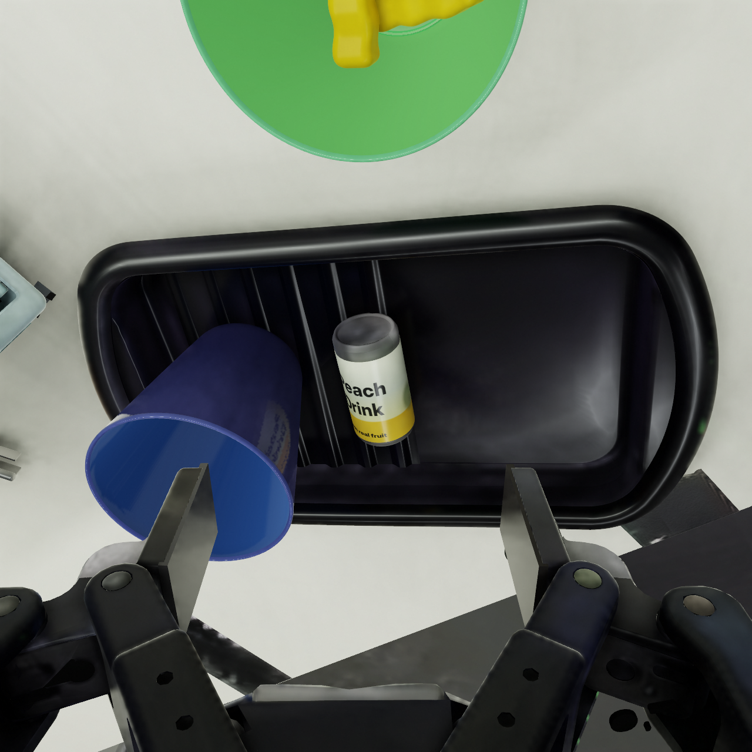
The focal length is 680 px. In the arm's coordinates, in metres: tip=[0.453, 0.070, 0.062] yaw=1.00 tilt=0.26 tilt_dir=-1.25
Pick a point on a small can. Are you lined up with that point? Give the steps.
Small can: pixel (371, 333)
Spot straight below the gripper: (411, 271)
Error right in the image ≈ -0.014 m
Error up in the image ≈ -0.021 m
Image right, in the arm's axes = (cos(yaw), sin(yaw)) = (cos(1.00), sin(1.00)) = (0.540, 0.841)
Image up, in the arm's axes = (-sin(yaw), cos(yaw)) = (-0.841, 0.540)
Move = error right * image right + error up * image up = -0.014 * (0.540, 0.841) + (-0.021) * (-0.841, 0.540) = (0.010, -0.023) m
Goal = tip + move = (0.453, 0.070) + (0.010, -0.023) = (0.463, 0.047) m
Length of the move = sqrt(0.010^2 + (-0.023)^2) = 0.025 m
Lined up (within 0.02 m)? 0.025 >= 0.02, so no
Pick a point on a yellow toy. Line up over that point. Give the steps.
Yellow toy: pixel (350, 40)
Spot straight below the gripper: (411, 271)
Error right in the image ≈ -0.016 m
Error up in the image ≈ 0.090 m
Image right, in the arm's axes = (cos(yaw), sin(yaw)) = (cos(1.00), sin(1.00)) = (0.540, 0.841)
Image up, in the arm's axes = (-sin(yaw), cos(yaw)) = (-0.841, 0.540)
Move = error right * image right + error up * image up = -0.016 * (0.540, 0.841) + 0.090 * (-0.841, 0.540) = (-0.084, 0.035) m
Goal = tip + move = (0.453, 0.070) + (-0.084, 0.035) = (0.369, 0.105) m
Length of the move = sqrt((-0.084)^2 + 0.035^2) = 0.091 m
Already lined up (within 0.02 m)? 0.091 >= 0.02, so no
